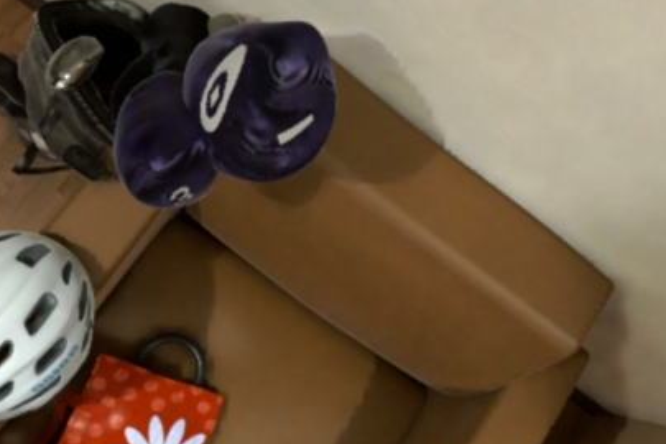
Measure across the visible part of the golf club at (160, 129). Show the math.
True span: about 8.5 cm
Opposite edges: (113, 147), (194, 118)
Span in pixels = sqrt((194 - 113)^2 + (147 - 118)^2) = 86 px
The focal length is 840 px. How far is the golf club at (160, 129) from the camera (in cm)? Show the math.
Depth = focal length * true span / span in pixels = 840 * 8.5 / 86 = 83.0 cm
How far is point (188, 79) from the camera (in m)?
0.83
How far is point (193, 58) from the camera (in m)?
0.84
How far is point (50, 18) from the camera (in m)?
1.01
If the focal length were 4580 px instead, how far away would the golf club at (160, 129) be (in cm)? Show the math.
Depth = focal length * true span / span in pixels = 4580 * 8.5 / 86 = 452.7 cm
